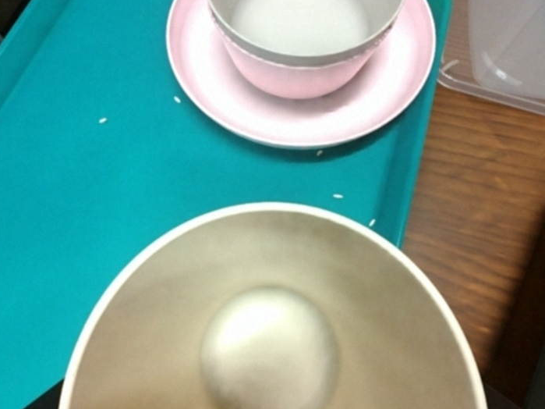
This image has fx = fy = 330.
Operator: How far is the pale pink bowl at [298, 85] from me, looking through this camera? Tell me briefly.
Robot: Roughly 8.2 in.
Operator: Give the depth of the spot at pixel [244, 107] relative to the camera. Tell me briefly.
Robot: 9.3 in, roughly.
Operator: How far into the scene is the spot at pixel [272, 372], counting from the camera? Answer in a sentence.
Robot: It's roughly 5.3 in from the lens.
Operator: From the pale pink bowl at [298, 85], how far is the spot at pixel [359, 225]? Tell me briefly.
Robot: Best guess: 6.3 in.
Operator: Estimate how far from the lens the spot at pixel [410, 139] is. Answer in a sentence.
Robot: I'd say 8.7 in.
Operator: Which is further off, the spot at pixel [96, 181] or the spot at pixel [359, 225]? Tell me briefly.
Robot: The spot at pixel [96, 181], by depth.
